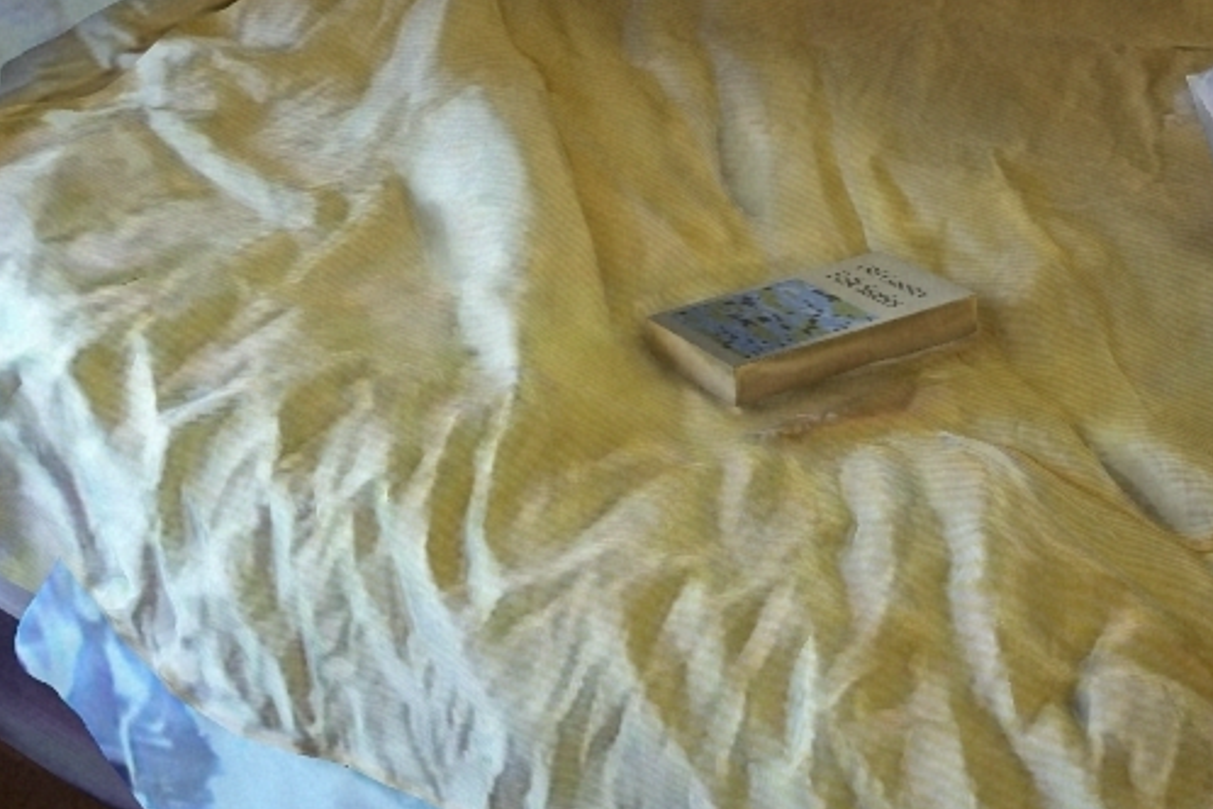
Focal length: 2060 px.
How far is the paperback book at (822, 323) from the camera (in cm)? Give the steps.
Real size: about 21.3 cm
Endpoints: (670, 367), (959, 285)
Apparent size = sqrt((959 - 670)^2 + (367 - 285)^2) = 300 px
Depth = focal length * real size / apparent size = 2060 * 21.3 / 300 = 146.3 cm
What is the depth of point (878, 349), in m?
1.406
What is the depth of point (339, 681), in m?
1.355
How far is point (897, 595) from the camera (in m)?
1.164
